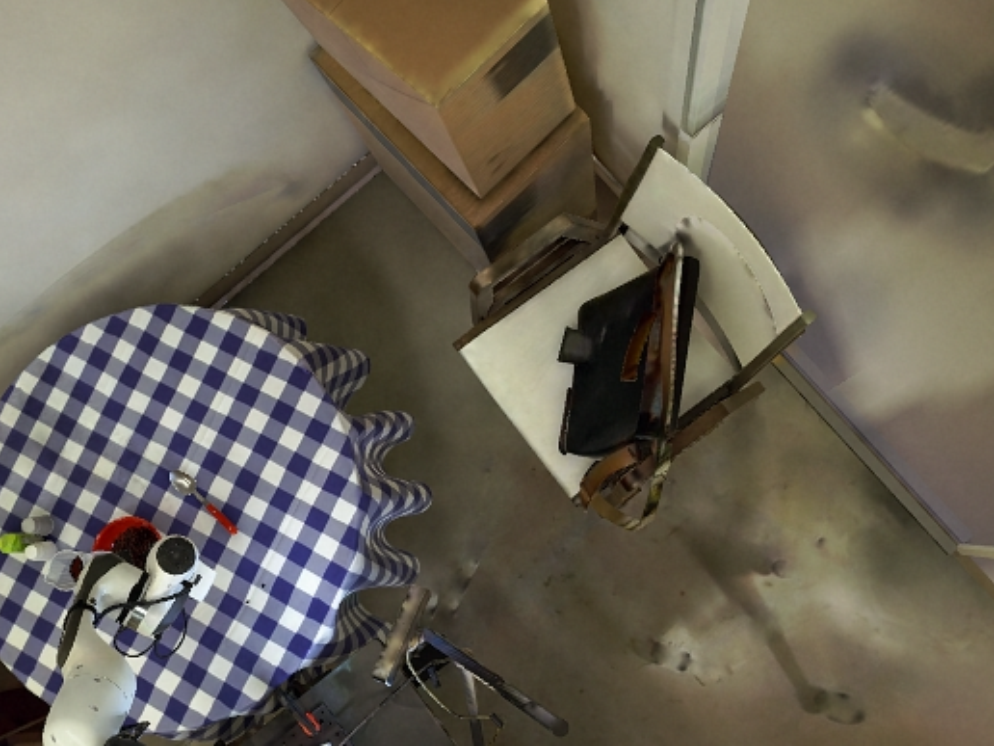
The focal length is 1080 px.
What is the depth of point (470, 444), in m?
2.975
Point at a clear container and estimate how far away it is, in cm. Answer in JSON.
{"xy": [62, 559], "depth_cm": 229.7}
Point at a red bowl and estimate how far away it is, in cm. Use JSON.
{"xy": [122, 523], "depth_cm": 229.4}
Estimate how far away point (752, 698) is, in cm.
275.3
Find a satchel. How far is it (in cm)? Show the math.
Location: (617, 332)
Edge pixels: (600, 514), (634, 277)
Size in pixels = sqrt((634 - 600)**2 + (514 - 277)**2) = 239 px
Actual size ~ 52.6 cm
Distance = focal length * actual size / size in pixels = 1080 * 52.6 / 239 = 237.7 cm
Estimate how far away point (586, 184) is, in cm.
262.2
